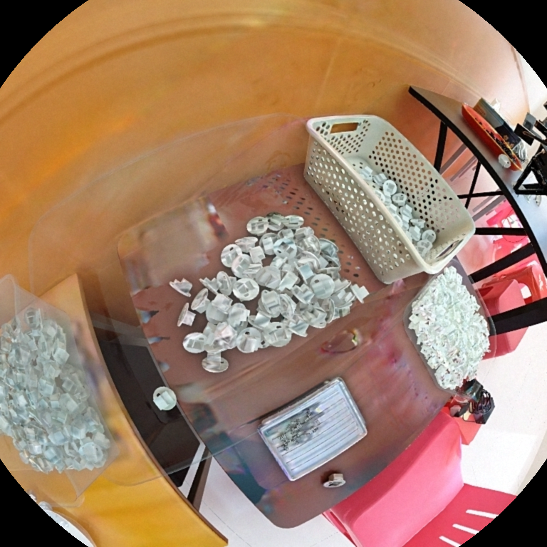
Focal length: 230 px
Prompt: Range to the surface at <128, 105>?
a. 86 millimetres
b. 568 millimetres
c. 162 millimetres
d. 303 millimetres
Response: c

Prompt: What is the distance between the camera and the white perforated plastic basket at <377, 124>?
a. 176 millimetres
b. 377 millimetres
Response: b

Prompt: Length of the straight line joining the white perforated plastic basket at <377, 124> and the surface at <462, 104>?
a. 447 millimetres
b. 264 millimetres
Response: b

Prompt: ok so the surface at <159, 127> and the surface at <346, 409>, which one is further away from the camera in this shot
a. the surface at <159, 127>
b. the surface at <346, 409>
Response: b

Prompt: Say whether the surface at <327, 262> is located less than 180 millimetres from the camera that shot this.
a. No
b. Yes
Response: a

